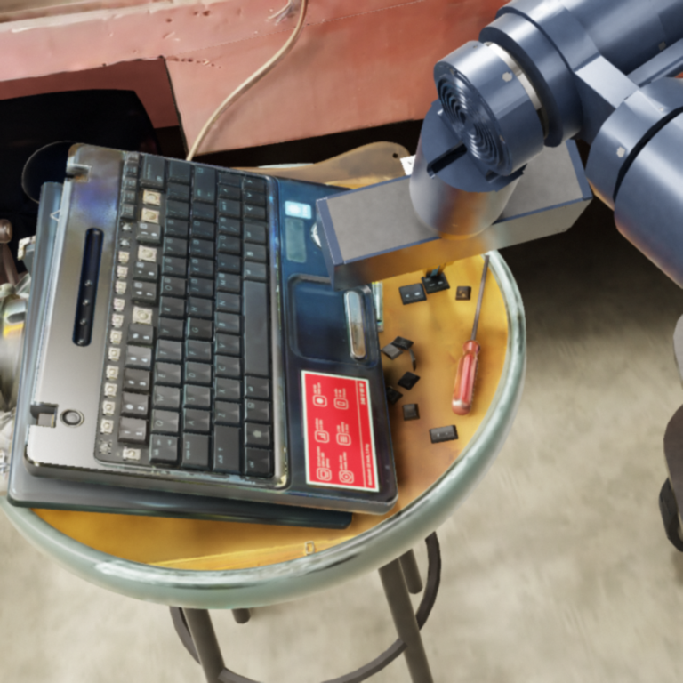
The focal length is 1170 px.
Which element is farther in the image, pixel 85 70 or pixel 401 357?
pixel 85 70

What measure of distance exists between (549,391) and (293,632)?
0.454 metres

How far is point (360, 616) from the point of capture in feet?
4.315

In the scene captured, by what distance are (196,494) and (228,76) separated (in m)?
0.617

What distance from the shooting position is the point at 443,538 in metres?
1.370

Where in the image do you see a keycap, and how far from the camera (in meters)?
[141, 230], 0.798 meters

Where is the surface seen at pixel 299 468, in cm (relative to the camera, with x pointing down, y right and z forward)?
(7.6, -2.5, 70.2)

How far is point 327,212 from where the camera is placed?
691 millimetres

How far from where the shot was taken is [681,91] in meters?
0.491

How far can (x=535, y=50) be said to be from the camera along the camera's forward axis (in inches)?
20.51

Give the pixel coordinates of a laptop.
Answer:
(262, 399)

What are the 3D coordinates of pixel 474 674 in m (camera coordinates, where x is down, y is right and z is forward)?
(0.357, 0.142, 1.249)

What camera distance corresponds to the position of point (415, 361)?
811 millimetres

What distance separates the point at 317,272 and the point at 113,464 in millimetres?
226

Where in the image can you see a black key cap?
[157,450]

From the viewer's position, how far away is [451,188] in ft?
1.930

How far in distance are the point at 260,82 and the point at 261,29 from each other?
6.0cm

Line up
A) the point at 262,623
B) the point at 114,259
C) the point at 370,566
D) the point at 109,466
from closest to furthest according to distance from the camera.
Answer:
the point at 109,466 < the point at 370,566 < the point at 114,259 < the point at 262,623

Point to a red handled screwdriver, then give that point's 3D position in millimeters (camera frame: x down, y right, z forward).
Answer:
(468, 389), at (32, 84, 773)

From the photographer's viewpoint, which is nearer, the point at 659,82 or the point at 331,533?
the point at 659,82

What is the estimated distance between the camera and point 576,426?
145.3 cm
